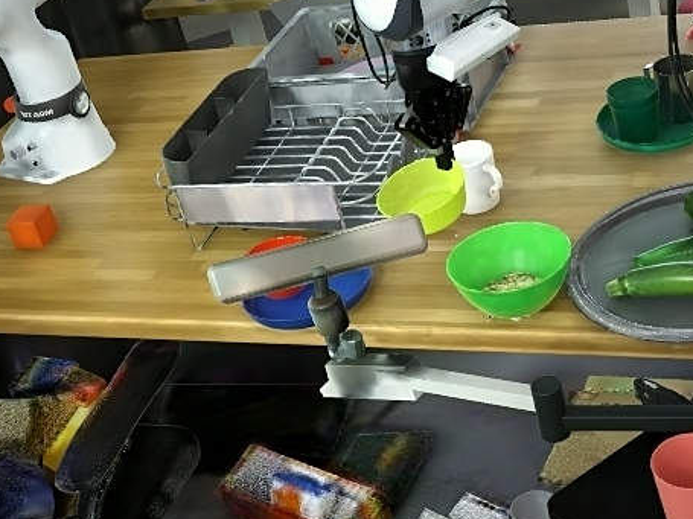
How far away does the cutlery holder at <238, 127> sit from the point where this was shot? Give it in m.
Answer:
That's 2.07 m.
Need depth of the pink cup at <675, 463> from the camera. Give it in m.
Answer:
The pink cup at <675, 463> sits about 1.29 m away.
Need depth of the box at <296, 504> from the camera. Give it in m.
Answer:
I'd estimate 2.32 m.
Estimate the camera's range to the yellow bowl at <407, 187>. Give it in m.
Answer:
It's roughly 1.76 m from the lens.
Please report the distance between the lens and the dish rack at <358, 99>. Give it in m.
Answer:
Its depth is about 2.12 m.
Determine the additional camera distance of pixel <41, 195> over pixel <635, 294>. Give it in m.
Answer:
Close to 0.68 m.
